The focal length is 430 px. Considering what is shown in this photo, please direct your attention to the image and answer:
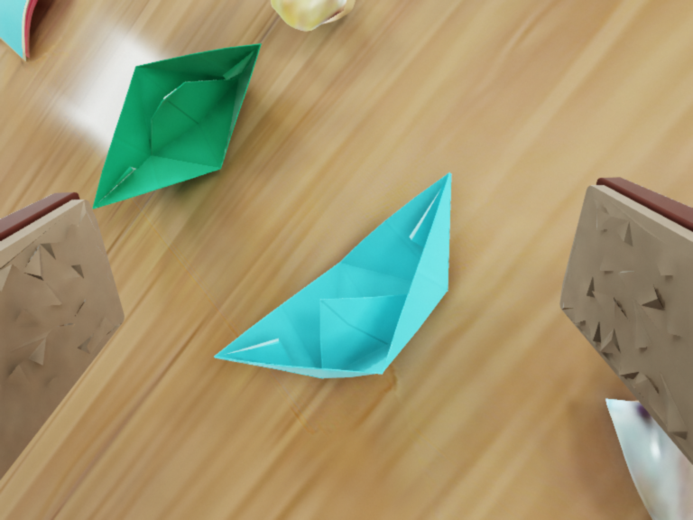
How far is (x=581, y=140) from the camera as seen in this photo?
0.883 ft

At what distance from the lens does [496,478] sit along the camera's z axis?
25.5 centimetres

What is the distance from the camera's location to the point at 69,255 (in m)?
0.06

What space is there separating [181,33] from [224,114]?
0.11 meters

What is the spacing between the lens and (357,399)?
29.3cm

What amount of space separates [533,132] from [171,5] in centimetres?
37.1

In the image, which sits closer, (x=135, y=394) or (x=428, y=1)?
(x=428, y=1)

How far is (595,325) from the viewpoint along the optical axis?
6.4 cm

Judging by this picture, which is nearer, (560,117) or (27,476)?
(560,117)

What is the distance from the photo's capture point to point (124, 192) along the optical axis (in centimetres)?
34.9

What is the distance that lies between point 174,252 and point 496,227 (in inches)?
10.46

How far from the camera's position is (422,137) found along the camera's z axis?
307 millimetres

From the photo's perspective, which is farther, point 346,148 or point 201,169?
point 201,169

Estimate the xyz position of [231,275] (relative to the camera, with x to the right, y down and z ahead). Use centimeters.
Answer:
(-9.4, 1.3, 34.7)

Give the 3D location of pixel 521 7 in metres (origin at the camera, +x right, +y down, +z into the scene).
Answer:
(0.122, -0.176, 0.297)

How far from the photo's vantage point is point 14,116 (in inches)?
19.22

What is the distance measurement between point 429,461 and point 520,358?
0.285 ft

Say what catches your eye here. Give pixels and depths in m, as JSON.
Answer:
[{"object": "cyan paper boat", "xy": [374, 289], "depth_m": 0.297}, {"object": "green paper boat", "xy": [161, 141], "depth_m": 0.376}]
